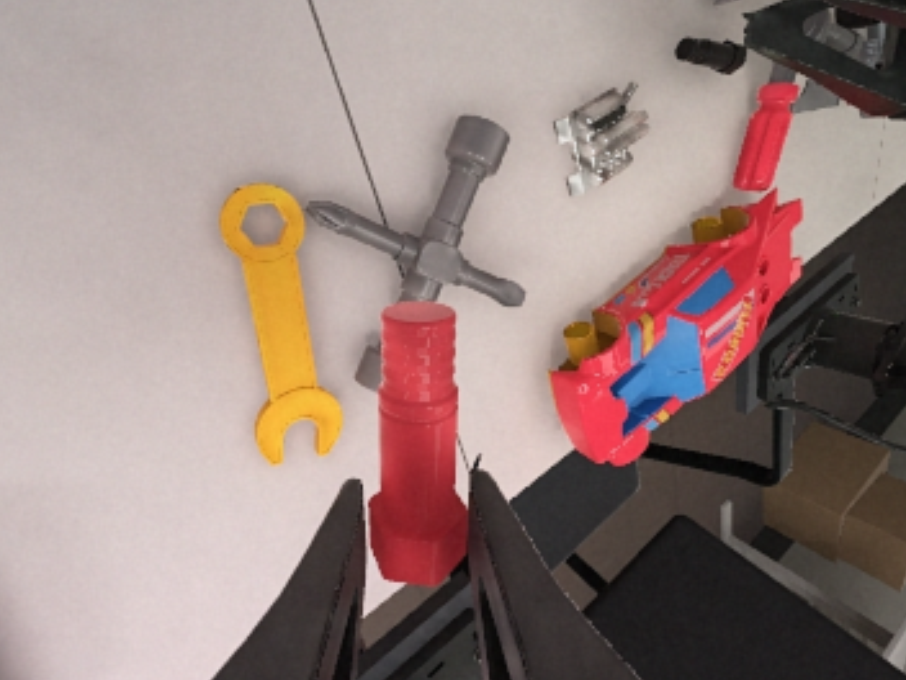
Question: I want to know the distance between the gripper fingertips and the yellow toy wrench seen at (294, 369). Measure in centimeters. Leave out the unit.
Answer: 13.6

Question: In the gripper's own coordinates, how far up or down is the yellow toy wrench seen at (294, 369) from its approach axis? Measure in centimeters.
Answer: down 5.1

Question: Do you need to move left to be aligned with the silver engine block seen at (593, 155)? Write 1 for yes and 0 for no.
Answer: 0

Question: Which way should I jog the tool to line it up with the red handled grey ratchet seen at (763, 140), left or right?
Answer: right

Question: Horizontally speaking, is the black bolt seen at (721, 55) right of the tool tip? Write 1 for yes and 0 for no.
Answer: 1

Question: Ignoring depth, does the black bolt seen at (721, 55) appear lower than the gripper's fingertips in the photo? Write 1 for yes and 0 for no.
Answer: 0

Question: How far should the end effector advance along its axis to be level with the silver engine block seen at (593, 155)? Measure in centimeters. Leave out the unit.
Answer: 21.2

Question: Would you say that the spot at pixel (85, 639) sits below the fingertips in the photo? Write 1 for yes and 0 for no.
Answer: 1

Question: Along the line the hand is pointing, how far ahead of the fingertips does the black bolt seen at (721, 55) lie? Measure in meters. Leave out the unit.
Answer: 0.283

